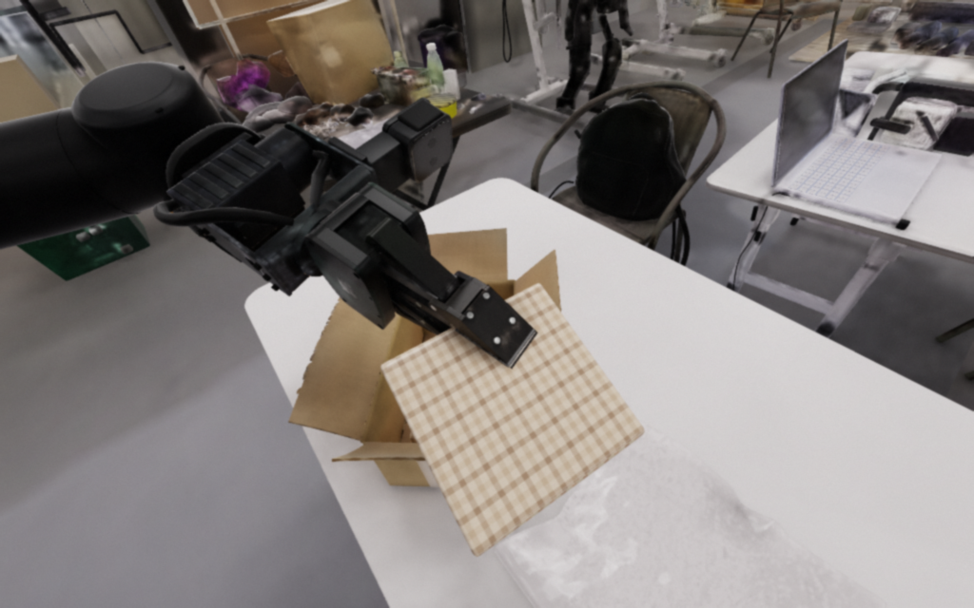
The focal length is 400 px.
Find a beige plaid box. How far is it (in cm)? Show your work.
Position in the image: (563, 427)
Edges: (427, 461), (602, 370)
Span in pixels = √((602 − 427)² + (461 − 370)²) = 197 px
Physical span ≈ 10.2 cm
Distance from the camera = focal length × physical span ÷ span in pixels = 400 × 10.2 ÷ 197 = 20.7 cm
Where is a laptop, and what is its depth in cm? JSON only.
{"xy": [808, 177], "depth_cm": 94.5}
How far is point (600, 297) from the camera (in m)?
0.612
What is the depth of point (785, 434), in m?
0.438
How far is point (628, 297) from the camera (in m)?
0.607
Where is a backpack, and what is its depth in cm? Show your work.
Position in the image: (625, 169)
Edges: (612, 105), (639, 221)
Span in pixels = √((639 − 612)² + (221 − 105)²) = 119 px
Physical span ≈ 38.4 cm
Distance from the camera = focal length × physical span ÷ span in pixels = 400 × 38.4 ÷ 119 = 129.1 cm
